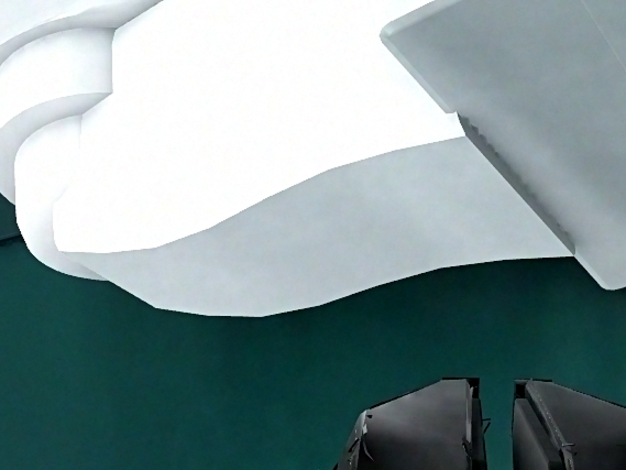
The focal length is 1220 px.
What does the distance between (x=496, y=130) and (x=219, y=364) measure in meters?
0.11

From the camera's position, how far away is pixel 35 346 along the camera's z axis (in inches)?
11.48

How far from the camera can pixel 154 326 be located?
272mm

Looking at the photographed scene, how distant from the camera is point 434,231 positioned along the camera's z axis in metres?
0.18

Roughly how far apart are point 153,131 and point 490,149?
0.190 feet

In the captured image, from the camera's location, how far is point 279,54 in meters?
0.18

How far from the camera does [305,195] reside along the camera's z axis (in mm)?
176

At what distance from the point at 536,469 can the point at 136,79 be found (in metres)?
0.14

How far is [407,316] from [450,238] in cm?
5.2

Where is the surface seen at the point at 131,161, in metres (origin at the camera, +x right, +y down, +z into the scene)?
(-0.029, -0.012, 0.196)

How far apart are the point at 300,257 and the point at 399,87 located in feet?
0.12

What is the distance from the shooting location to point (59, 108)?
0.21 m

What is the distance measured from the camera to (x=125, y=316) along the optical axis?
10.95 inches

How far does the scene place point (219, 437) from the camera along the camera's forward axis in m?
0.25

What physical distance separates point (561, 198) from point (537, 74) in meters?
0.03

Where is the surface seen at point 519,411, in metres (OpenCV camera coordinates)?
(0.017, 0.014, 0.096)

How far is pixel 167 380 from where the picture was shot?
0.868 ft

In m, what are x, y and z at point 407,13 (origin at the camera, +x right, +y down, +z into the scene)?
(0.011, -0.026, 0.142)
